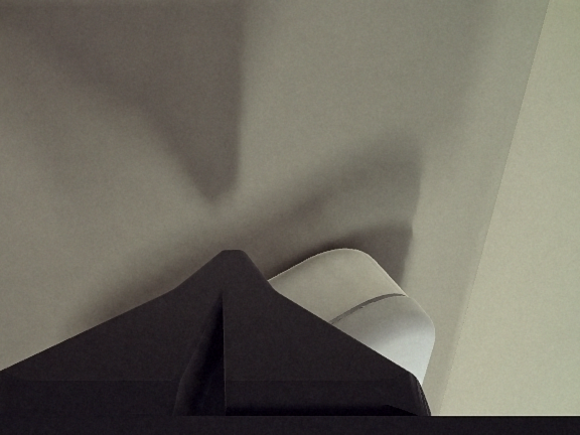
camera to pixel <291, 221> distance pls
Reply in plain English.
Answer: From where the picture was taken, pixel <291, 221> is about 0.185 metres away.
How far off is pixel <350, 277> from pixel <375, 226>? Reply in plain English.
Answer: The segment joining pixel <375, 226> and pixel <350, 277> has a length of 0.020 metres.
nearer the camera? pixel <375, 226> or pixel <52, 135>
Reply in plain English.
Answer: Out of pixel <375, 226> and pixel <52, 135>, closest to the camera is pixel <52, 135>.
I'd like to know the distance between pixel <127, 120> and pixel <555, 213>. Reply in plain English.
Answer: Pixel <127, 120> and pixel <555, 213> sit about 0.171 metres from each other.
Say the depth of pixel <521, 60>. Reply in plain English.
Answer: From the lens, pixel <521, 60> is about 0.193 metres away.
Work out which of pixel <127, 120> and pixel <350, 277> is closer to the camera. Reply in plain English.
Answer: For pixel <127, 120> versus pixel <350, 277>, closer to the camera is pixel <127, 120>.
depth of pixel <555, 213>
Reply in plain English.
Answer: Seen from the camera, pixel <555, 213> lies at a depth of 0.271 metres.
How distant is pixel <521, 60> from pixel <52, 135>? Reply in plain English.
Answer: The real-world distance between pixel <52, 135> and pixel <521, 60> is approximately 0.108 metres.
